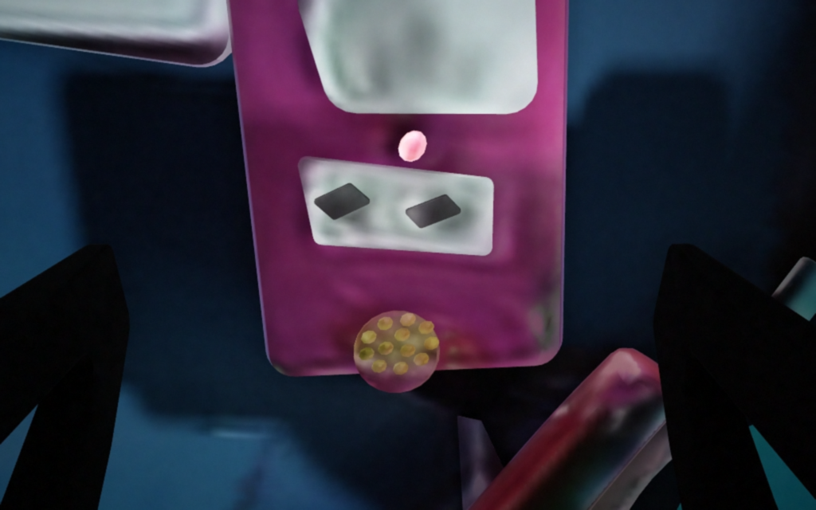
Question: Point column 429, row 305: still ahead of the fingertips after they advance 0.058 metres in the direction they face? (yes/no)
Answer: no

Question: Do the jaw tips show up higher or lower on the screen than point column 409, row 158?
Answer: In the camera image, the jaw tips appear lower than point column 409, row 158.

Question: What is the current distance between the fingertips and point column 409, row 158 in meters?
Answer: My estimate: 0.036 metres.

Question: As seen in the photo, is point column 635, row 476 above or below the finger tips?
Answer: Point column 635, row 476 appears below the finger tips in the photo.

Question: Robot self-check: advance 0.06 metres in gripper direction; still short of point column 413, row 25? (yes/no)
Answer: no

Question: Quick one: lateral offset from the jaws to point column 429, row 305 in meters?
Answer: Maybe 0.006 metres right.

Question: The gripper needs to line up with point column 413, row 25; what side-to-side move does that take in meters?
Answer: 0.003 metres right, approximately.

